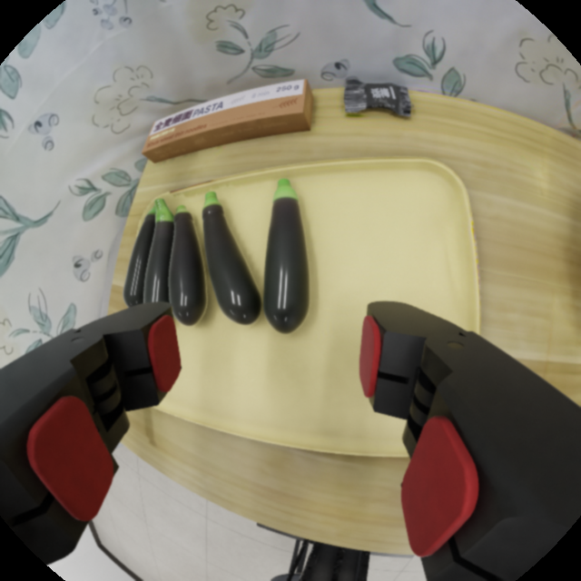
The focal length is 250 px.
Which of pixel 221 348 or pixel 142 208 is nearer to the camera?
pixel 221 348

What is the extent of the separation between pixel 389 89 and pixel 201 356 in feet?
1.34

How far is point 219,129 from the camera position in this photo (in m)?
0.28

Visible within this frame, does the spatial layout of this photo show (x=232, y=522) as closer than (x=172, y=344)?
No

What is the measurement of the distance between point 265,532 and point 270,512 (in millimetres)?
1252

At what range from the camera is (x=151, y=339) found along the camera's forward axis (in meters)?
0.09

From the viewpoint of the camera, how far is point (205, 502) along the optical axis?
41.50 inches

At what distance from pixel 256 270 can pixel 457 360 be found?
9.24 inches

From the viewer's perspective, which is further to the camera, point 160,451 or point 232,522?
point 232,522

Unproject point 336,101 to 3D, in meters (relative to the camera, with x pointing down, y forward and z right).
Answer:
(-0.258, 0.274, 0.062)

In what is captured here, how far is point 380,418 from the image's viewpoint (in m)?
0.22

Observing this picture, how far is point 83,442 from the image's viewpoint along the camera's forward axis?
43 millimetres

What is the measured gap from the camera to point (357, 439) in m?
0.22

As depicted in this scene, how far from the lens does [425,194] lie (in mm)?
226

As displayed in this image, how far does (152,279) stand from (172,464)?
0.28 meters

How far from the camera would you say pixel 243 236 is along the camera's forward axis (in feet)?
0.93

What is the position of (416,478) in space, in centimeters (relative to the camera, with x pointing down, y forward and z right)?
(4.6, 4.4, 3.1)
